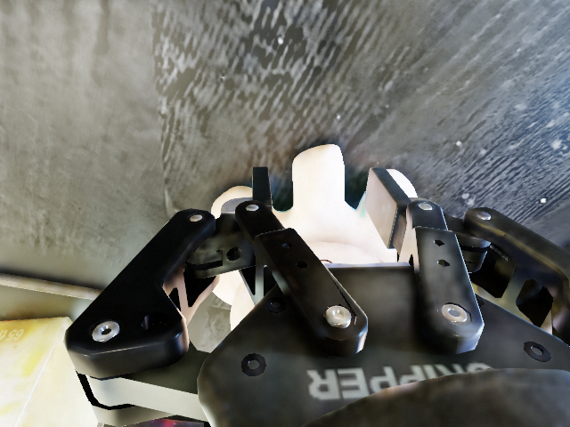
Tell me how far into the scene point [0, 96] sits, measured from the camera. ~18.2 cm
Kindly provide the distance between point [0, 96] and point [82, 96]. ~4.1 cm
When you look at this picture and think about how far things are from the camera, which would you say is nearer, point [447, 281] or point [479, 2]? Point [447, 281]
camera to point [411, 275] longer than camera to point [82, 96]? No
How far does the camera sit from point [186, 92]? ~18.7 cm
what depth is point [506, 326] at ~8.1 cm
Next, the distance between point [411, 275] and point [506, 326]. ~2.4 cm
